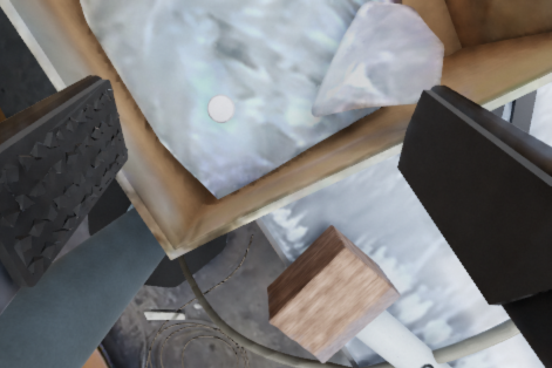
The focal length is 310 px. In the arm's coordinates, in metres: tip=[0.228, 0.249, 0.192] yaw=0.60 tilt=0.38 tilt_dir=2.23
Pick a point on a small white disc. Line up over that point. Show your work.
Small white disc: pixel (224, 106)
Going straight down, the gripper lands at: (265, 120)
Gap right in the image ≈ -0.024 m
Gap up in the image ≈ 0.007 m
Image right, in the arm's axes = (cos(yaw), sin(yaw)) = (cos(0.60), sin(0.60)) = (0.825, 0.565)
Image up, in the arm's axes = (-sin(yaw), cos(yaw)) = (-0.565, 0.825)
Move = gap right × image right + gap up × image up = -0.024 × (0.825, 0.565) + 0.007 × (-0.565, 0.825) = (-0.024, -0.008) m
Goal = tip + move = (0.228, 0.249) + (-0.024, -0.008) = (0.204, 0.241) m
Length of the move = √((-0.024)² + (-0.008)²) = 0.025 m
Lined up before the move (within 0.02 m)? 0.025 ≥ 0.02, so no
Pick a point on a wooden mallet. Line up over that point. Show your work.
Wooden mallet: pixel (347, 279)
Going straight down, the gripper lands at: (265, 120)
Gap right in the image ≈ 0.068 m
Gap up in the image ≈ -0.120 m
Image right, in the arm's axes = (cos(yaw), sin(yaw)) = (cos(0.60), sin(0.60)) = (0.825, 0.565)
Image up, in the arm's axes = (-sin(yaw), cos(yaw)) = (-0.565, 0.825)
Move = gap right × image right + gap up × image up = 0.068 × (0.825, 0.565) + (-0.120) × (-0.565, 0.825) = (0.124, -0.061) m
Goal = tip + move = (0.228, 0.249) + (0.124, -0.061) = (0.352, 0.188) m
Length of the move = √(0.124² + (-0.061)²) = 0.138 m
Lined up before the move (within 0.02 m)? 0.138 ≥ 0.02, so no
